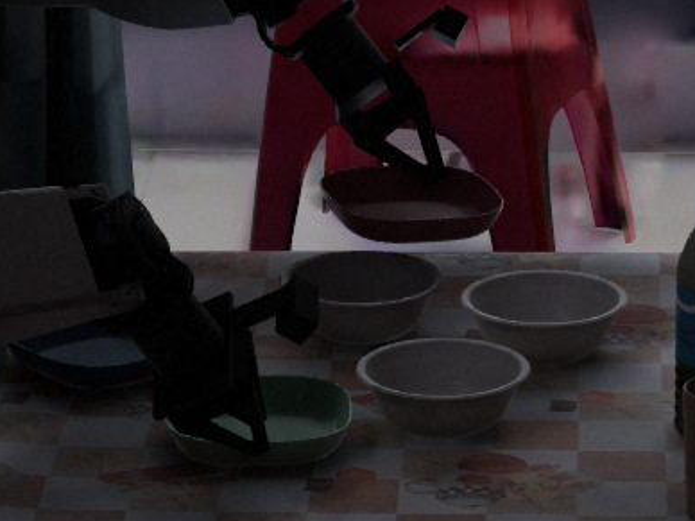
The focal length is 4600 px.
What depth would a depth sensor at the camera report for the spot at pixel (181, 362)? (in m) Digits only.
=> 3.38
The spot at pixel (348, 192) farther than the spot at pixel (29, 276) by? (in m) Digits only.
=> 0.63
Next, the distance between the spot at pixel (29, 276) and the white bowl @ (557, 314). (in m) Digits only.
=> 0.68
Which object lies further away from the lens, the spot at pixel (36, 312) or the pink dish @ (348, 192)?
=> pink dish @ (348, 192)
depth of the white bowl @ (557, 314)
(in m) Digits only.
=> 3.79
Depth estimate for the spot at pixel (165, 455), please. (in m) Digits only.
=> 3.54
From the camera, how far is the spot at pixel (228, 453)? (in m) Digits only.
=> 3.49
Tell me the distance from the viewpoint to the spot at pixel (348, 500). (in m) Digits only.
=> 3.45
